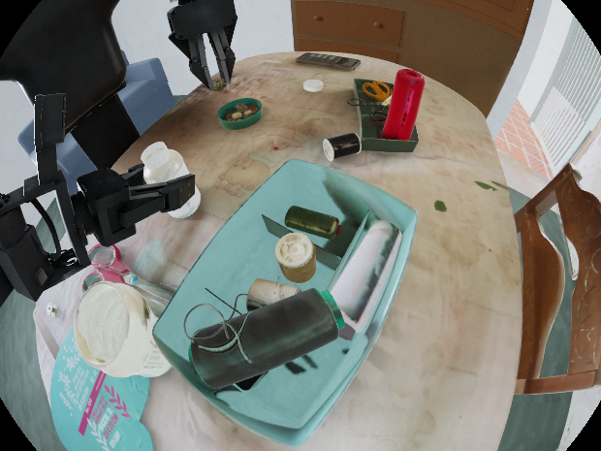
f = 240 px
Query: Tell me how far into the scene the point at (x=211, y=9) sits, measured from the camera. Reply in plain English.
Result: Looks like 18.6 cm.
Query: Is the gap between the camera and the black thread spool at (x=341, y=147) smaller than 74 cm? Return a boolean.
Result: True
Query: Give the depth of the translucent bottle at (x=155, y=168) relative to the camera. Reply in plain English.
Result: Around 22.8 cm.
